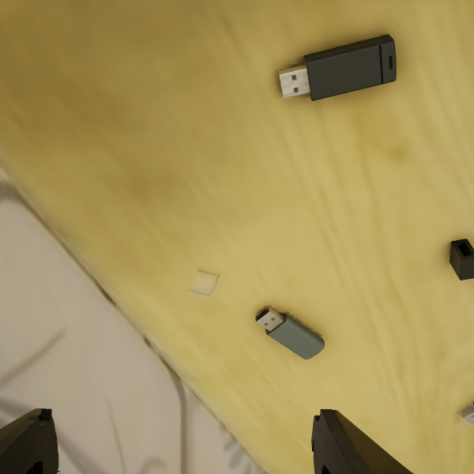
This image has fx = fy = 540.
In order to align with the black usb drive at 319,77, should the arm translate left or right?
Easy: right.
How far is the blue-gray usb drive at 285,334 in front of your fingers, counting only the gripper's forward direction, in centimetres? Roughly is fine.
19 centimetres or so.
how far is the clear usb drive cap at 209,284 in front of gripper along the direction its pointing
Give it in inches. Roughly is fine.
7 inches more.
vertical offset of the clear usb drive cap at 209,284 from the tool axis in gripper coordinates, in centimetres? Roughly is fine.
Move the gripper 5 centimetres down.
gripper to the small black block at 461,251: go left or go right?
Pretty sure it's right.
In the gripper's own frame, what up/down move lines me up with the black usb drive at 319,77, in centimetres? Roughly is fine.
The gripper should go 6 centimetres up.
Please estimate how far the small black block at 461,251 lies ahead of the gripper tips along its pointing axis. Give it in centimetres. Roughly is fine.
Around 19 centimetres to go.
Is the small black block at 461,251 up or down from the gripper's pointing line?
Move the gripper down.
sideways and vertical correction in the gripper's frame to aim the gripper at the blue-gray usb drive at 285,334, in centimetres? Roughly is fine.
It's 5 centimetres right and 10 centimetres down.
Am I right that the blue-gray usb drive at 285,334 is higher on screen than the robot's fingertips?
Yes.
